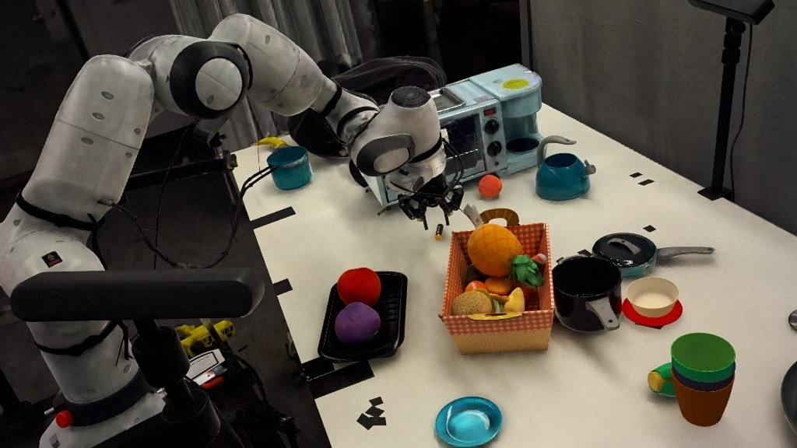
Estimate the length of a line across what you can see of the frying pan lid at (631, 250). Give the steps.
Actual size ≈ 11.0 cm
Edge pixels: (593, 250), (656, 250)
Size in pixels = 656 − 593 = 63 px
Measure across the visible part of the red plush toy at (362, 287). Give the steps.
Actual size ≈ 8.1 cm
Edge pixels: (337, 287), (380, 287)
Size in pixels = 380 − 337 = 43 px
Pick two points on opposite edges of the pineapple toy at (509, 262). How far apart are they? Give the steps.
Actual size ≈ 15.2 cm
Edge pixels: (471, 233), (541, 286)
Size in pixels = √((541 − 471)² + (286 − 233)²) = 88 px
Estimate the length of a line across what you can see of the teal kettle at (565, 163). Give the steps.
Actual size ≈ 13.4 cm
Edge pixels: (564, 200), (567, 139)
Size in pixels = √((567 − 564)² + (200 − 139)²) = 61 px
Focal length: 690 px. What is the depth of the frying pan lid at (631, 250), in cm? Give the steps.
Depth = focal length × actual size / size in pixels = 690 × 11.0 / 63 = 120.5 cm
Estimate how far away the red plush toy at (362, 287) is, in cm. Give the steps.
Depth = focal length × actual size / size in pixels = 690 × 8.1 / 43 = 130.0 cm
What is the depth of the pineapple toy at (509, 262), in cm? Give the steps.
Depth = focal length × actual size / size in pixels = 690 × 15.2 / 88 = 119.2 cm
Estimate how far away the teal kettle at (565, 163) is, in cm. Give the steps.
Depth = focal length × actual size / size in pixels = 690 × 13.4 / 61 = 151.6 cm
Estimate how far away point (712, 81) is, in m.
1.893
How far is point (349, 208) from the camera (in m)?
1.695
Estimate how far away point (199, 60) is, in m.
0.891
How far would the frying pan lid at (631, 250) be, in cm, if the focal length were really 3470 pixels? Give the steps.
Depth = focal length × actual size / size in pixels = 3470 × 11.0 / 63 = 605.9 cm
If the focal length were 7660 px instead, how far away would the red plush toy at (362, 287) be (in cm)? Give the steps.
Depth = focal length × actual size / size in pixels = 7660 × 8.1 / 43 = 1442.9 cm
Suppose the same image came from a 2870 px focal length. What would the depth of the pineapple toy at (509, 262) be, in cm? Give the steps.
Depth = focal length × actual size / size in pixels = 2870 × 15.2 / 88 = 495.7 cm
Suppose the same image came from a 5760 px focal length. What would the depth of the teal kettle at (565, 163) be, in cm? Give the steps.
Depth = focal length × actual size / size in pixels = 5760 × 13.4 / 61 = 1265.3 cm
